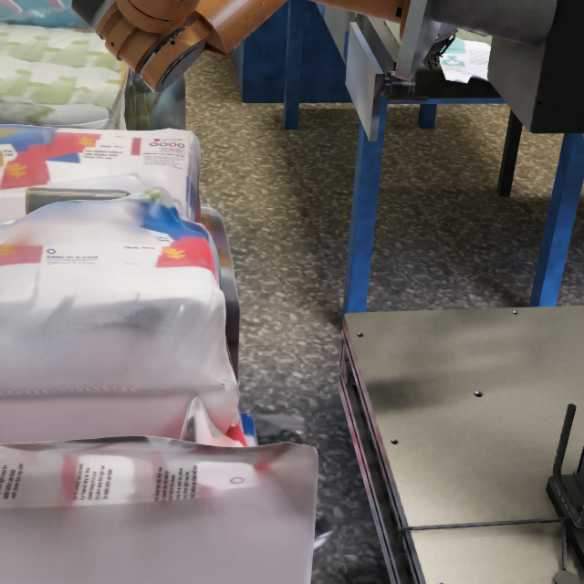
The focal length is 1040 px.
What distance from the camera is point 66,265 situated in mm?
1538

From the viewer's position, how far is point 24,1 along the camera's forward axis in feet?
7.74

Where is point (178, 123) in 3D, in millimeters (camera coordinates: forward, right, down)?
(2598, -283, -419)

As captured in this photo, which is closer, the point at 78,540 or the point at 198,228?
the point at 78,540

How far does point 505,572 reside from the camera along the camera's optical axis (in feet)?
3.81

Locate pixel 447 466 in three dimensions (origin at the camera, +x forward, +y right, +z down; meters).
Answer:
(1.303, 0.194, 0.218)

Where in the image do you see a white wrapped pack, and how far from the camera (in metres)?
(119, 276), 1.532 metres

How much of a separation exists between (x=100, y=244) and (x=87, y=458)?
0.34 m

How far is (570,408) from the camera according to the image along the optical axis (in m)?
1.17

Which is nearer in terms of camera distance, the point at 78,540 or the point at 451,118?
the point at 78,540

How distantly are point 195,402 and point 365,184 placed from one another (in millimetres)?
671

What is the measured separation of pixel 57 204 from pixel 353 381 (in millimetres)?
548

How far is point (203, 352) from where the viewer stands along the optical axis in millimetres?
1550

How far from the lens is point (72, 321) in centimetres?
150.2

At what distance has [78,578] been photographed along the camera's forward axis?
1247 millimetres

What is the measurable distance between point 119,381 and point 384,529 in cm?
46.0

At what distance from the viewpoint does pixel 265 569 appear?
4.206 ft

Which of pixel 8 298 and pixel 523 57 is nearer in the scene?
pixel 523 57
